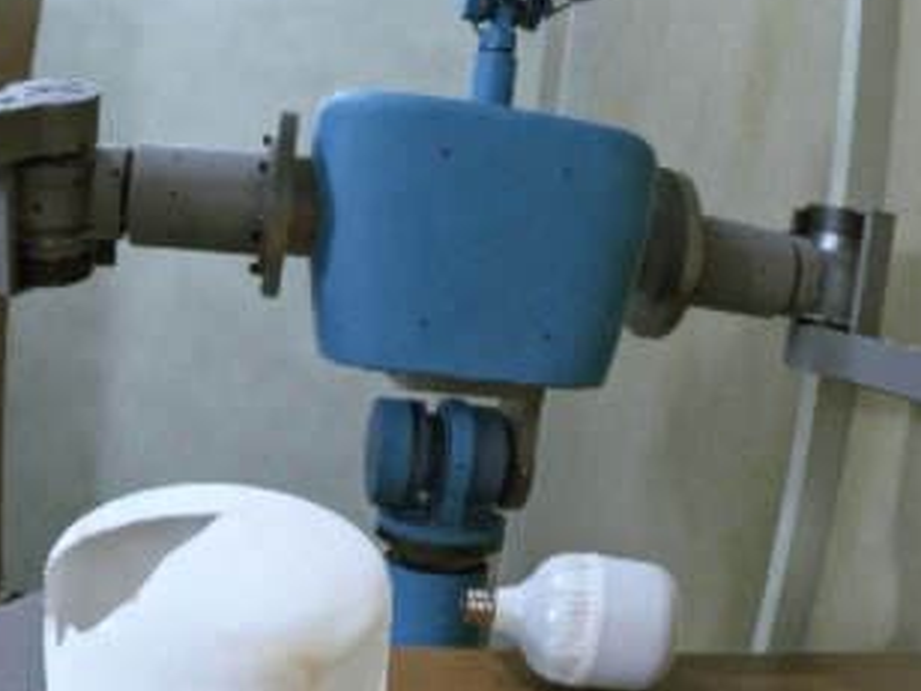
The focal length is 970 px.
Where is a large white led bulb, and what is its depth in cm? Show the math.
Location: (587, 617)
Endpoints: (461, 610), (681, 628)
Size in the image = √((681 − 461)² + (628 − 610)²) = 221 px
Physical size ≈ 15.5 cm
Depth = focal length × physical size ÷ size in the image = 970 × 15.5 ÷ 221 = 68.0 cm
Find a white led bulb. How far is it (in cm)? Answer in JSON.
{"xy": [207, 629], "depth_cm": 21.1}
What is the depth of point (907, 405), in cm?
101.2
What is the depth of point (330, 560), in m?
0.239
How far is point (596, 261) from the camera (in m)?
0.806
